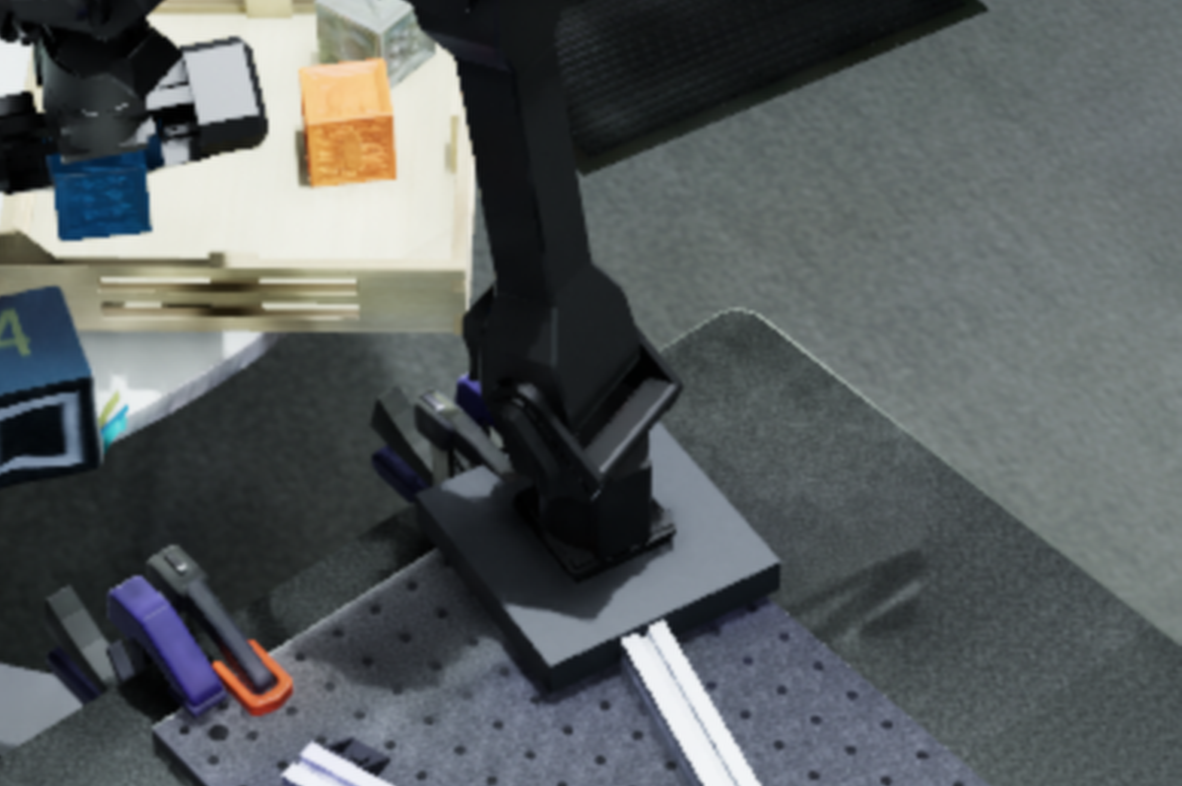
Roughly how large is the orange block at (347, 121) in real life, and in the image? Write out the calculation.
Physical span ≈ 7.3 cm
Opposite edges: (342, 64), (354, 182)
Span in pixels = √((354 − 342)² + (182 − 64)²) = 119 px
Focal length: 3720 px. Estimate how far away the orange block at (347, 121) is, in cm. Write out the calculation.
Depth = focal length × physical span / span in pixels = 3720 × 7.3 / 119 = 228.2 cm
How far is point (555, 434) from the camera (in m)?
1.872
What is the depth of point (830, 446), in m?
2.049
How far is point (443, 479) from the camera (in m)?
2.070
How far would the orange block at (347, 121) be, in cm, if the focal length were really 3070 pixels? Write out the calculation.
Depth = focal length × physical span / span in pixels = 3070 × 7.3 / 119 = 188.3 cm
